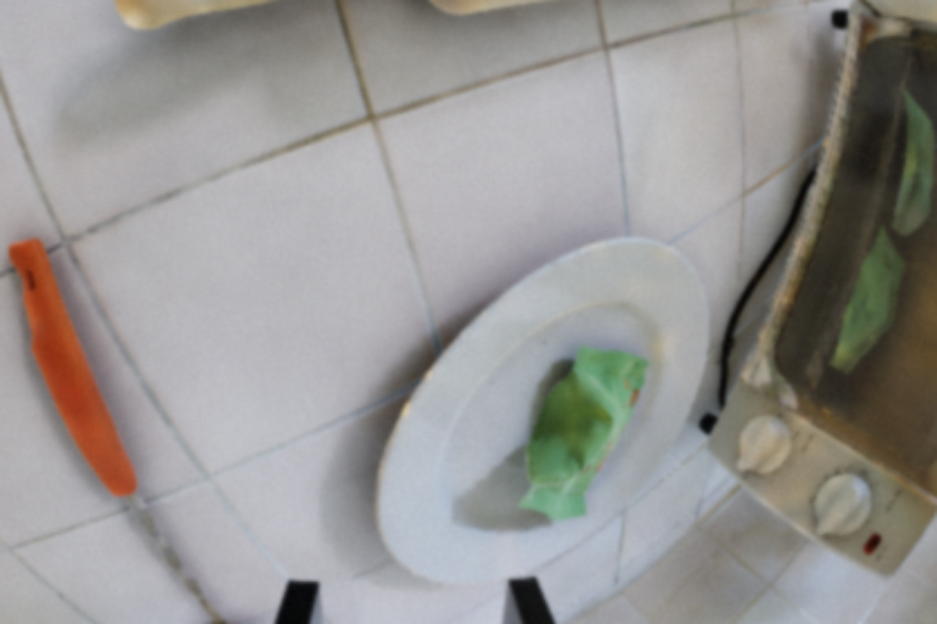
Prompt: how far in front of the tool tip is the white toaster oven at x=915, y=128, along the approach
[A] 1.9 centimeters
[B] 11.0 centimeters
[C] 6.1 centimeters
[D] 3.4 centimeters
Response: B

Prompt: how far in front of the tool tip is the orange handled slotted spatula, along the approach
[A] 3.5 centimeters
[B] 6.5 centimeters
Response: A

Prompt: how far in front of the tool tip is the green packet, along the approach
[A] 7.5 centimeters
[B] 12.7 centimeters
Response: B

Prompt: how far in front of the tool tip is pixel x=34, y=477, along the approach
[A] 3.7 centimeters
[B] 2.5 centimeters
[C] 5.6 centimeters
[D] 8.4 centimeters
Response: C

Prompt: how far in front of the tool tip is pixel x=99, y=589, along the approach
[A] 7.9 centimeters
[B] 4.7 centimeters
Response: A

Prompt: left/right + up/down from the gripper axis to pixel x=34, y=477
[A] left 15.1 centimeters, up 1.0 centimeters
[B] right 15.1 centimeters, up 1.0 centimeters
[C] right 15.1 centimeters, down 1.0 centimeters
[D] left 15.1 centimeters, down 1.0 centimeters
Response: D

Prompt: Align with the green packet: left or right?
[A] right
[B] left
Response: A

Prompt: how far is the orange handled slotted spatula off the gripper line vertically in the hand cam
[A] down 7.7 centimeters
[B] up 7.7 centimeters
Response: B

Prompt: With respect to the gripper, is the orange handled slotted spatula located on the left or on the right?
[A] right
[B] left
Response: B

